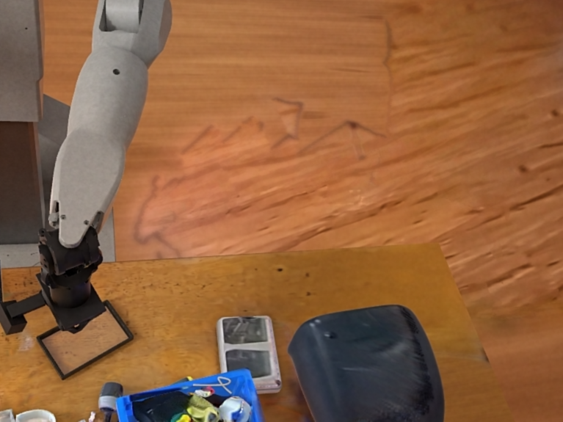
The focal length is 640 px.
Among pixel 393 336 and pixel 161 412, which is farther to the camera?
pixel 393 336

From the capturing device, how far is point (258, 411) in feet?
3.376

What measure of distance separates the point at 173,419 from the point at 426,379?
1.320 feet

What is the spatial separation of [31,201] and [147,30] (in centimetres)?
78.6

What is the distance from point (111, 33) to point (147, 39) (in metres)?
0.055

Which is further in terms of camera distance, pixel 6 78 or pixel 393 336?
pixel 6 78

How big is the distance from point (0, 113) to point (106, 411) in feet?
2.273

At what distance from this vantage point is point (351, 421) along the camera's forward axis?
983mm

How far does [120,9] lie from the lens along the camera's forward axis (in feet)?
3.349

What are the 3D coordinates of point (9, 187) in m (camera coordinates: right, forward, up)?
(-0.663, 1.571, 0.057)

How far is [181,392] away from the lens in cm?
102.4

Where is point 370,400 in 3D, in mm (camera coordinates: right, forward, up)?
(137, 993, -292)

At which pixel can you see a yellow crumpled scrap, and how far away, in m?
(203, 412), 1.006 m

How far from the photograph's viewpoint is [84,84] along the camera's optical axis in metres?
0.951

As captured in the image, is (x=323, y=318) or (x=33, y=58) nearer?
(x=323, y=318)

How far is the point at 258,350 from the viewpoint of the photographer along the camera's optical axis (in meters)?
1.152

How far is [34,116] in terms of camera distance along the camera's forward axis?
4.538 ft

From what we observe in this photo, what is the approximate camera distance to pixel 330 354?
101.6 centimetres
